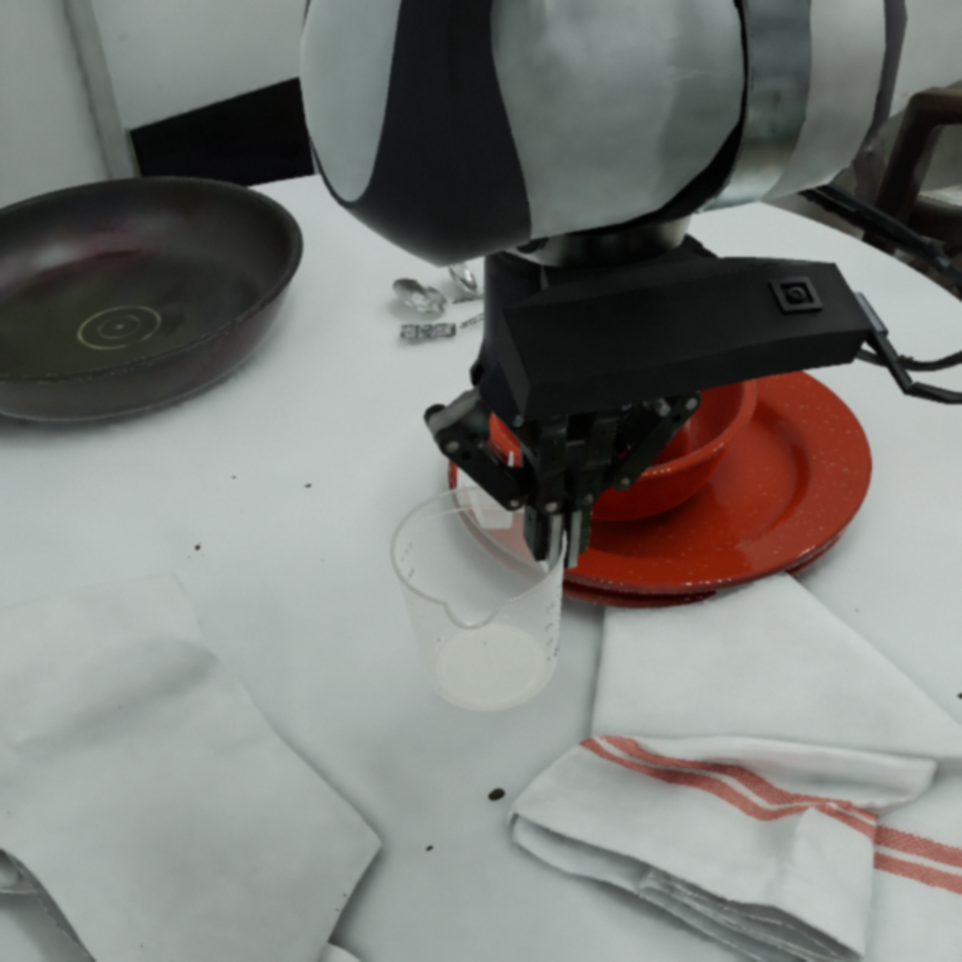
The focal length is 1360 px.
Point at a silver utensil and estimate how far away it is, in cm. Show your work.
Pixel: (403, 284)
Endpoints: (394, 282), (447, 309)
Apparent size = sqrt((447 - 394)**2 + (309 - 282)**2) = 59 px
Physical size ~ 4.7 cm
Distance from the camera = focal length * physical size / apparent size = 1360 * 4.7 / 59 = 108.3 cm
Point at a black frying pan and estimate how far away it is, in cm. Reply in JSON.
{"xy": [131, 269], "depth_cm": 114.9}
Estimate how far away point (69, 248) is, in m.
1.16
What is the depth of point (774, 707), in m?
0.68
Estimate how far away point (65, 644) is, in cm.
68.9
